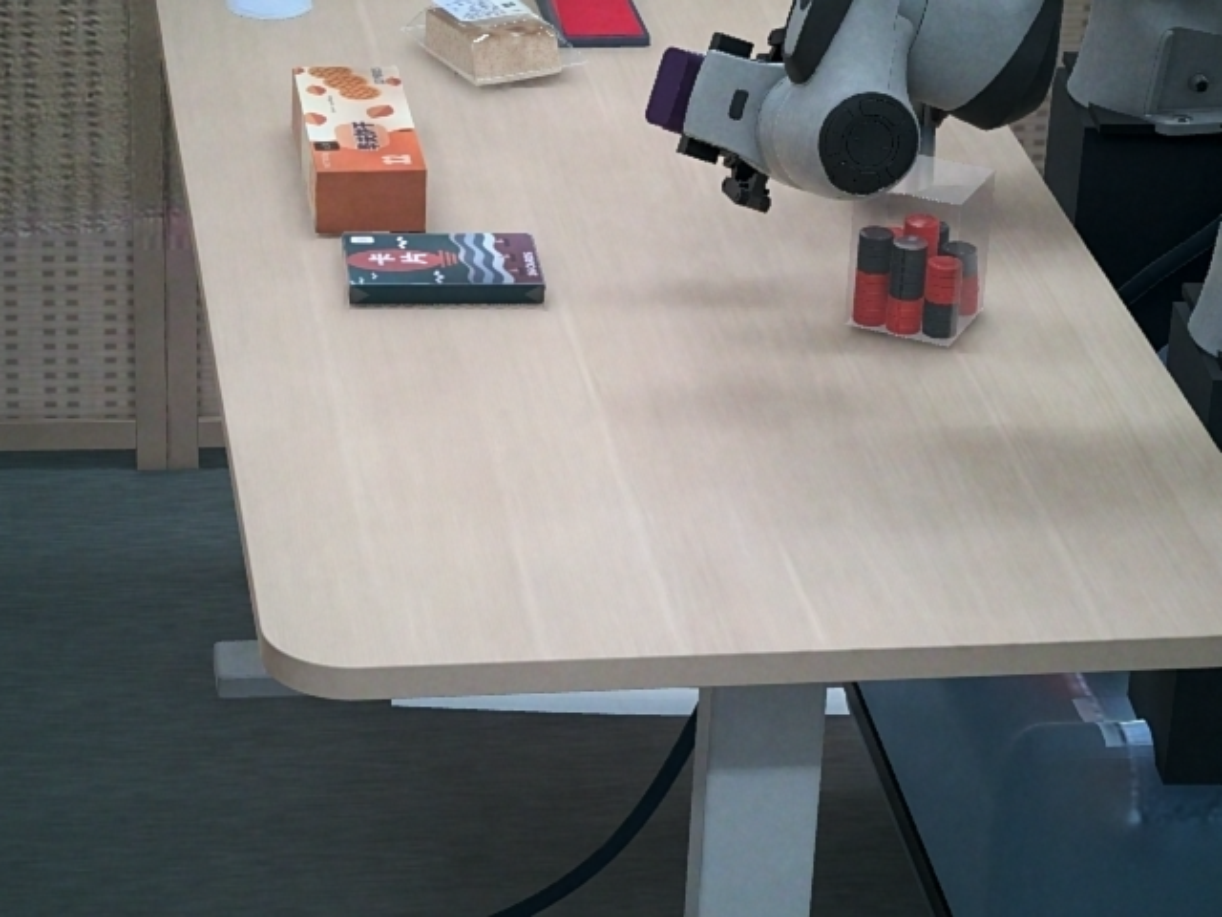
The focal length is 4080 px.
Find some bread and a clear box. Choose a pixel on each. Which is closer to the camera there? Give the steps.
Bread: at (503, 41), depth ≈ 345.8 cm
Clear box: at (942, 214), depth ≈ 298.8 cm
Depths: 298.8 < 345.8
Answer: clear box
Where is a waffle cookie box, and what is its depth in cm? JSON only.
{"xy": [377, 144], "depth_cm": 319.8}
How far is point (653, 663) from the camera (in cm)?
259.2
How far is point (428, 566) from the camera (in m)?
2.683
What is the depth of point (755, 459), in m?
2.848
